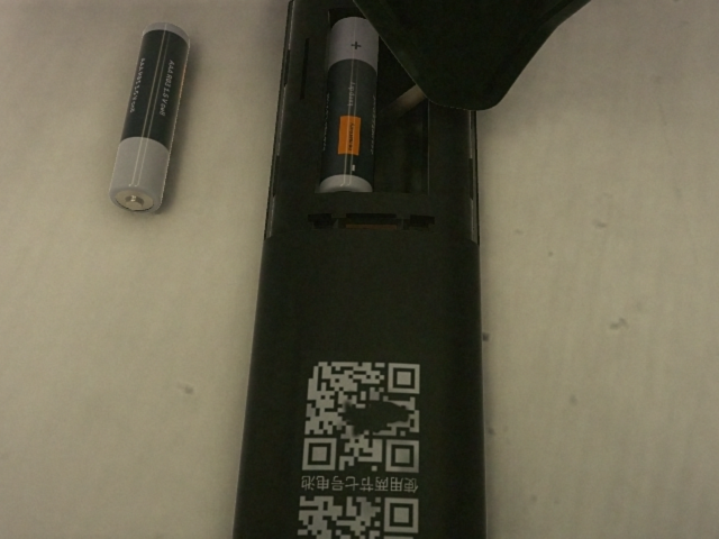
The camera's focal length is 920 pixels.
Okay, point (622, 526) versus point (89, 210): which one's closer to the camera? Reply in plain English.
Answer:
Point (622, 526) is the nearer one.
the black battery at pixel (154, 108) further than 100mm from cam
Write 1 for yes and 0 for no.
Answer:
1
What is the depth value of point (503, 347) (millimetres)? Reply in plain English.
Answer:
Approximately 170mm.
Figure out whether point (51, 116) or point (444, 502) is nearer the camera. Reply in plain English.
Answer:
That's point (444, 502).
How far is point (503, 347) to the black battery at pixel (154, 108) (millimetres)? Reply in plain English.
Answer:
Close to 85mm.
